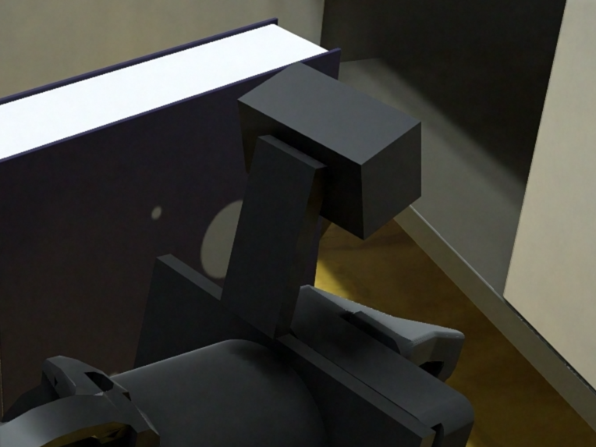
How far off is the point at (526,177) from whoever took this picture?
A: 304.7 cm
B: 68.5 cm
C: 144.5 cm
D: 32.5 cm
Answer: B
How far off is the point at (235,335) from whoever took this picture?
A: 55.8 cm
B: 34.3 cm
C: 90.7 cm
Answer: B
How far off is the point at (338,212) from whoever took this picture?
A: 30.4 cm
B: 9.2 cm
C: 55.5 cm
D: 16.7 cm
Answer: A
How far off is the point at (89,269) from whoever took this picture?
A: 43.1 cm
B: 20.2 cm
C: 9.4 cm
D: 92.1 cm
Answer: A
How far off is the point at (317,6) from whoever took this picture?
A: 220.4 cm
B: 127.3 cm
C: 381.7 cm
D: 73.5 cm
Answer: D
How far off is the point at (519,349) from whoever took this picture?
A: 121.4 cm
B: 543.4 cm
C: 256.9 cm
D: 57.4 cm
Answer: D
